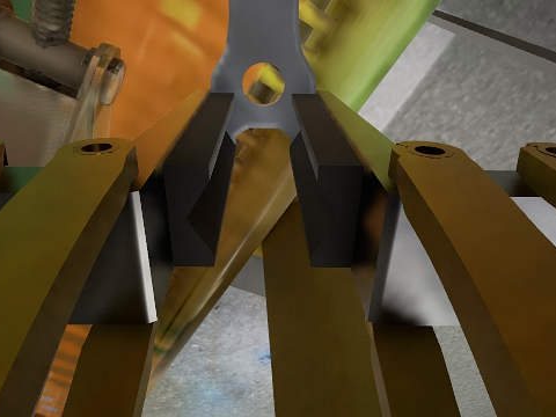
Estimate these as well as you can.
Work out how far the flat silver wrench near (270, 21) is from the camera's viewpoint. Measure in millimeters. It's roughly 114 mm from the lens.
Which one is farther, camera-wise: pixel (144, 46) or pixel (386, 110)? I'd go with pixel (386, 110).
How do pixel (111, 276) and pixel (94, 102) compare, which is closer to the camera? Pixel (111, 276) is closer to the camera.
